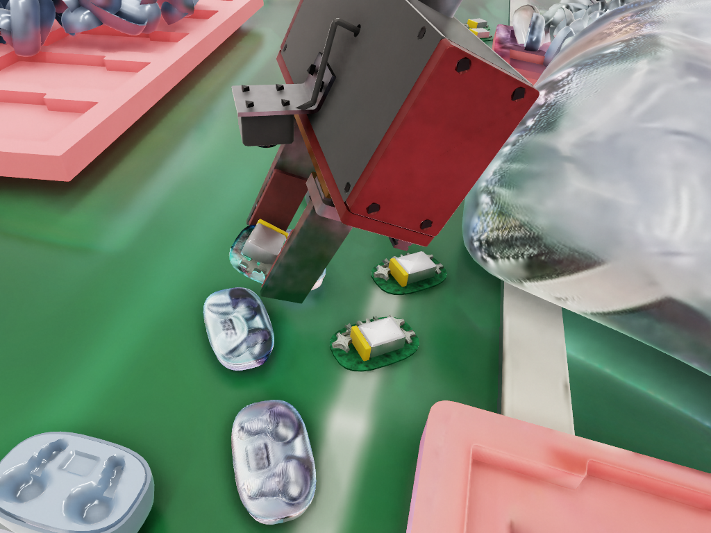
(1) How far from the camera would you say the spot at pixel (228, 411) is? A rough figure will do. Spell it out.
Solution: Twenty-seven centimetres.
(2) Calculate the distance from the spot at pixel (228, 411) to the inner tray at pixel (225, 320). A rough figure will do. Spell it out.
Solution: Six centimetres.
(3) Judging by depth only, is the inner tray at pixel (225, 320) nearer to the viewer than the spot at pixel (485, 417)?
Solution: No.
(4) Looking from the camera, how much further away is the spot at pixel (491, 46) than the spot at pixel (441, 327)? A rough figure will do. Spell it out.
Solution: Forty-seven centimetres.
(5) Determine the additional camera distance of the circuit board at pixel (369, 350) over the spot at pixel (384, 517). A rough figure will do. Spell it out.
Solution: Six centimetres.
(6) What's the distance between the circuit board at pixel (369, 350) and the spot at pixel (491, 46)? A rough figure will do. Spell it out.
Solution: Sixty-six centimetres.
(7) If you stretched a string from the spot at pixel (485, 417) straight to the spot at pixel (384, 517), how long would it be? A rough figure will do. Spell it out.
Solution: Six centimetres.
(8) Tell me the distance from the camera to the spot at pixel (191, 519). A rough figure will do. Spell it out.
Solution: Twenty-three centimetres.
